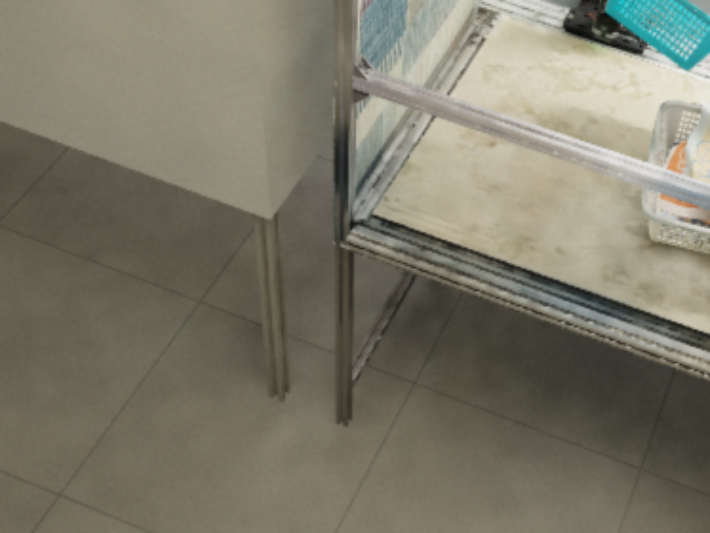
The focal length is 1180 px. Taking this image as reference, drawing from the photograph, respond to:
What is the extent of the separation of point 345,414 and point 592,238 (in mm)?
853

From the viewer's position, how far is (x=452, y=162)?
2.427 m

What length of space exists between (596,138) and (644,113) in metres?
0.143

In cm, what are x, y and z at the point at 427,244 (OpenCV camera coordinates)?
(14.1, -4.3, 232.1)

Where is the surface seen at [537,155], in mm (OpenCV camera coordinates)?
(379, -232, 2444)

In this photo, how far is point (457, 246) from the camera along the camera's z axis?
2.294 metres

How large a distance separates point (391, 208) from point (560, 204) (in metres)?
0.341

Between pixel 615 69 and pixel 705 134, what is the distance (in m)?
0.325

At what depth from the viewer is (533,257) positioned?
89.34 inches

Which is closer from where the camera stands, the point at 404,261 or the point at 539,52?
the point at 404,261

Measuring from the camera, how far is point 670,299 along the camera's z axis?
2.206m

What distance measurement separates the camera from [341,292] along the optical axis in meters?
2.528

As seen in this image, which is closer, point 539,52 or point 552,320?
point 552,320

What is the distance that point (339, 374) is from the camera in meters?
2.754

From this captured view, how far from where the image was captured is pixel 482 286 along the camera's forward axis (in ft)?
7.403

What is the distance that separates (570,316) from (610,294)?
89 mm

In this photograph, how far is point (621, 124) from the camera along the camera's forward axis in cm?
250.6

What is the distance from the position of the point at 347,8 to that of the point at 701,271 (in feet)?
2.864

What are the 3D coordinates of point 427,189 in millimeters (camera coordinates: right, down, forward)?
(144, -155, 2380)

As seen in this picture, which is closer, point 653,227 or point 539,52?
point 653,227

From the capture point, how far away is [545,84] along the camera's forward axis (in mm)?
2583
